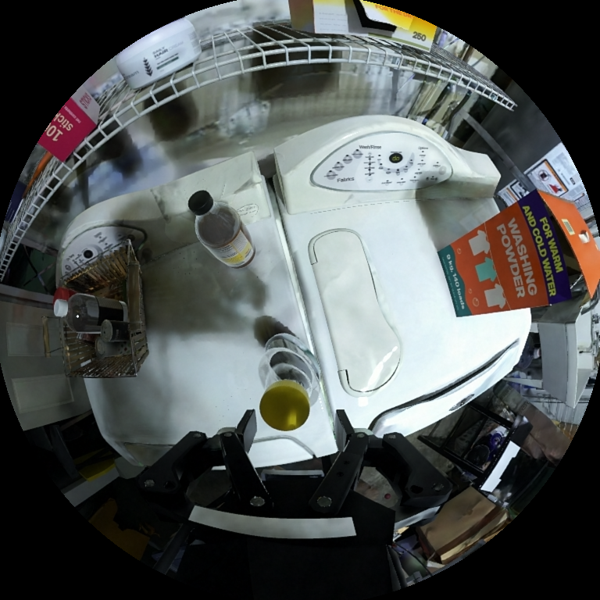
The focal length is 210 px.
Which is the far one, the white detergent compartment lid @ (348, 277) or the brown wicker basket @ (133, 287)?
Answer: white detergent compartment lid
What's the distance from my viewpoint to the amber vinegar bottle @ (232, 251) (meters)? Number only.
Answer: 0.301
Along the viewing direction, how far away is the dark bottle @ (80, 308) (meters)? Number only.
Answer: 0.224
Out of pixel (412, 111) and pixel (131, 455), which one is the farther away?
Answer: pixel (412, 111)
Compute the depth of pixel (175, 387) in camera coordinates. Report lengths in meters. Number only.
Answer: 0.362
